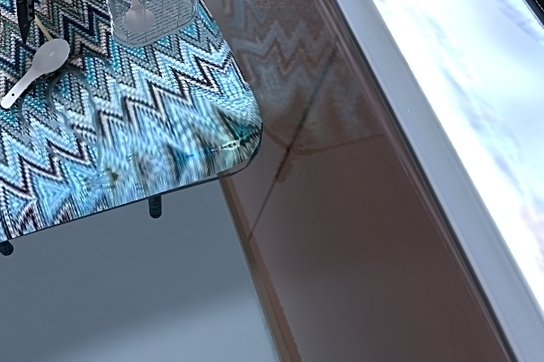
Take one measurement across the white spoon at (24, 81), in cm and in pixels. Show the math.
Actual size: about 13.5 cm
Edges: (1, 105), (66, 40)
Size in the image = sqrt((66 - 1)^2 + (105 - 40)^2) = 92 px
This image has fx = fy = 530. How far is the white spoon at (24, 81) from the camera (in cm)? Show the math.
Distance from the camera = focal length * actual size / size in the image = 530 * 13.5 / 92 = 77.8 cm
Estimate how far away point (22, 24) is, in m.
0.64
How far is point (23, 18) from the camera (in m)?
0.63
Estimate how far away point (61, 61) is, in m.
0.78
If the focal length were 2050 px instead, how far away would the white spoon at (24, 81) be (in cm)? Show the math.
Distance from the camera = focal length * actual size / size in the image = 2050 * 13.5 / 92 = 300.8 cm
